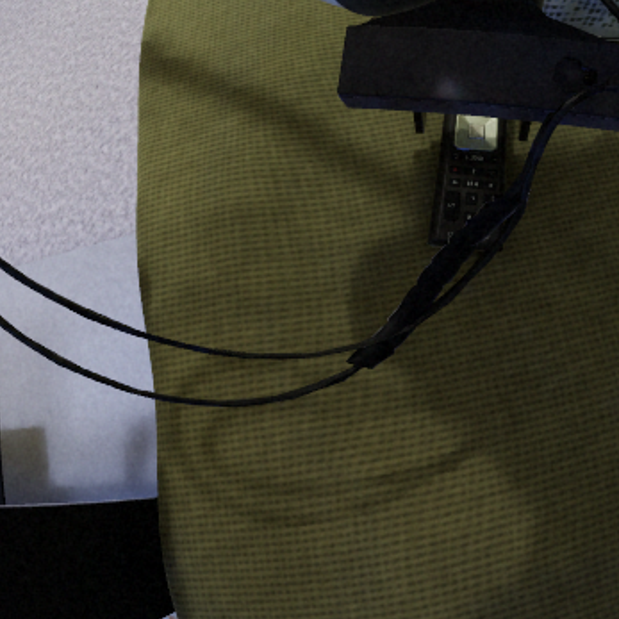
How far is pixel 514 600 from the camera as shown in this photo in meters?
0.31

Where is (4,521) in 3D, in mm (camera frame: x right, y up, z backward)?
(-177, -120, -267)

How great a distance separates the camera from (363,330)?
40.0 cm

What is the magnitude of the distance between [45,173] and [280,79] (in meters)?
0.80

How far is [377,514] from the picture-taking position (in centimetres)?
33.9

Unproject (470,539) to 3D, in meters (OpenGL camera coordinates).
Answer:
(0.098, -0.152, -0.328)

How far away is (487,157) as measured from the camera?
15.35 inches

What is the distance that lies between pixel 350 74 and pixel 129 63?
1.03 meters

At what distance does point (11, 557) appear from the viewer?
0.26 metres

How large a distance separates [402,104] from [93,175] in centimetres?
92.2

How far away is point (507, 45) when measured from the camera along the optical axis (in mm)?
207

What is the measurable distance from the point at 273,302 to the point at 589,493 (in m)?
0.26

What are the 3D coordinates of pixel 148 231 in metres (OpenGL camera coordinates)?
(-0.133, 0.061, -0.439)

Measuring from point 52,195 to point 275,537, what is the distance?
91.9 cm

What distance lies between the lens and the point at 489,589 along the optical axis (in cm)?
31.2

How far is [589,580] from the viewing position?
304mm

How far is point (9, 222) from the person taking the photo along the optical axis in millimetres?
1039
